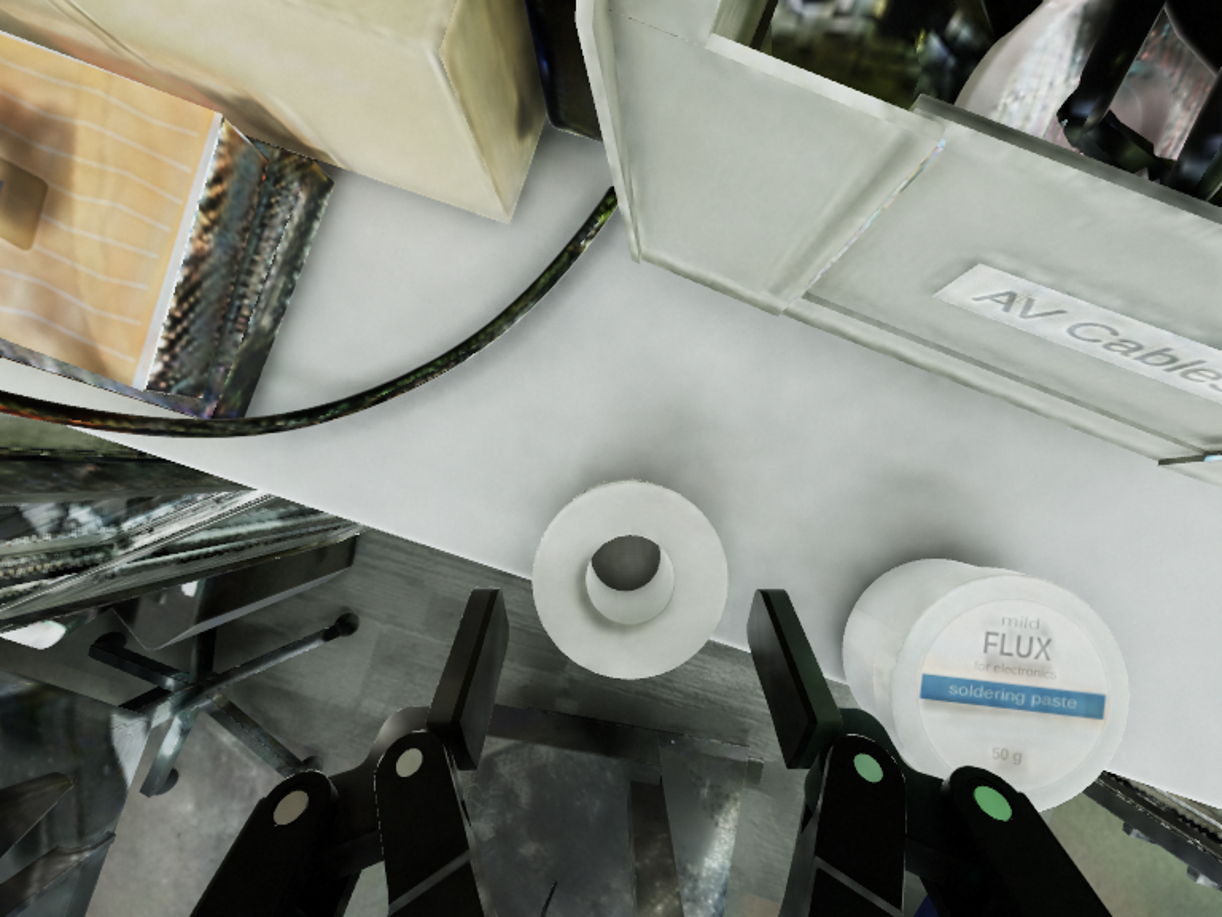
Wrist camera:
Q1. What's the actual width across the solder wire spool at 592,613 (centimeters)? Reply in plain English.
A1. The width of the solder wire spool at 592,613 is 5.1 cm.

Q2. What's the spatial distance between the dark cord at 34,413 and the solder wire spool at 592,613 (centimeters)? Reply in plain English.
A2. A straight line from the dark cord at 34,413 to the solder wire spool at 592,613 would be 14.3 cm long.

